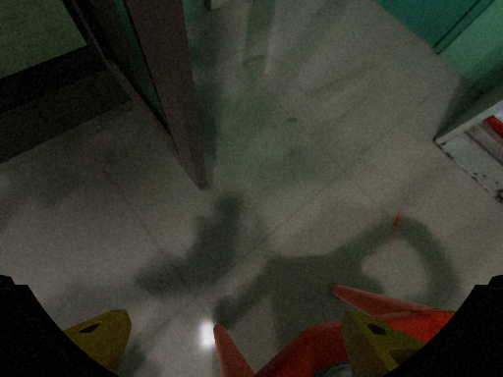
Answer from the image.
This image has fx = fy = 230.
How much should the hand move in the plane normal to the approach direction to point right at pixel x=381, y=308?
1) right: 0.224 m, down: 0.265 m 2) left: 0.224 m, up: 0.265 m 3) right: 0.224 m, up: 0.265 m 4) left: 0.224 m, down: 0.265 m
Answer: 1
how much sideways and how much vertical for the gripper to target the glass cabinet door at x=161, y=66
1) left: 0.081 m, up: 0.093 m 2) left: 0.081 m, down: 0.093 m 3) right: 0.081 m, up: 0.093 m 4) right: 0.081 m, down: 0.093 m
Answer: 1
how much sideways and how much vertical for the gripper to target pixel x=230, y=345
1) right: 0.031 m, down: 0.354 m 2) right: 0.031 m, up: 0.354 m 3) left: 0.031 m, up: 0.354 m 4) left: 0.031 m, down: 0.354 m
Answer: 4
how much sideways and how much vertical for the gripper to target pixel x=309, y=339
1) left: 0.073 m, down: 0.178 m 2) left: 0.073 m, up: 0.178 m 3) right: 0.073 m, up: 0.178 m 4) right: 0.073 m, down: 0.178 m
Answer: 4
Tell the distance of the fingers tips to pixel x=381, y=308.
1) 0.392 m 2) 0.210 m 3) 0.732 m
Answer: 1
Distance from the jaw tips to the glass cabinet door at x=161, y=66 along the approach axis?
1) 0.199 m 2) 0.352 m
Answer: 1
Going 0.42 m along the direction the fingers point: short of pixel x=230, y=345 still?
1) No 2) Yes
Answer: 1
